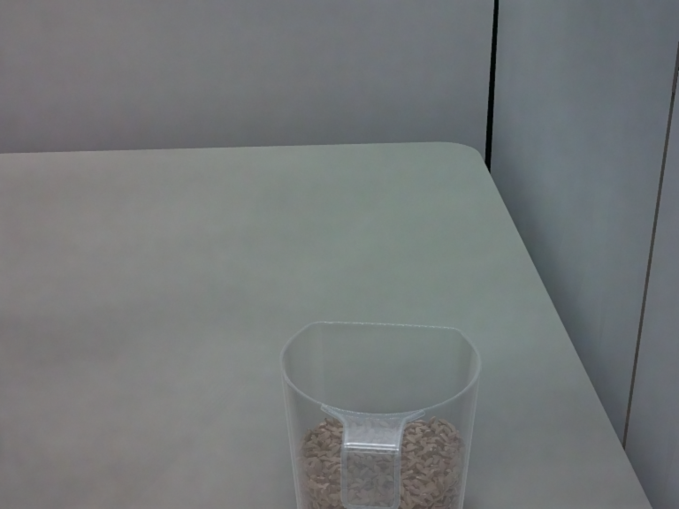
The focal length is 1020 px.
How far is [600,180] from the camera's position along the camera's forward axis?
0.495 meters

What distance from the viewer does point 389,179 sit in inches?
28.74

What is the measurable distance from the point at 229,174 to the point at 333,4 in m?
0.154

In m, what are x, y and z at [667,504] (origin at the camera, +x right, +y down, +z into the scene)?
(0.129, 0.098, 0.401)

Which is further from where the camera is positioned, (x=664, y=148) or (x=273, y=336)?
(x=273, y=336)

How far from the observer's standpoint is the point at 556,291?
1.944ft

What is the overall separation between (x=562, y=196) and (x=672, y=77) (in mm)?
184

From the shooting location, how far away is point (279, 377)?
0.495 metres

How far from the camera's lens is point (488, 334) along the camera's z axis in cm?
53.0

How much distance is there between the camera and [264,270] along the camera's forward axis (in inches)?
23.65

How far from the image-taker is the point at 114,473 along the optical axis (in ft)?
1.410

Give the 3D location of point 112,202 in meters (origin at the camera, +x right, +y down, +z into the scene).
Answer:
(-0.155, -0.035, 0.698)

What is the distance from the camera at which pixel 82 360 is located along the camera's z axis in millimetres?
512

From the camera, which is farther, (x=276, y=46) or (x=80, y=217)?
(x=276, y=46)

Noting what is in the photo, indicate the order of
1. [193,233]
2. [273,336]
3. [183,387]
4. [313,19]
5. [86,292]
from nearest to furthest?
[183,387] < [273,336] < [86,292] < [193,233] < [313,19]

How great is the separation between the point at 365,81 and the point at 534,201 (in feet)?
0.683

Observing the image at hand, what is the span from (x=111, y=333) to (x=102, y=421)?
81 mm
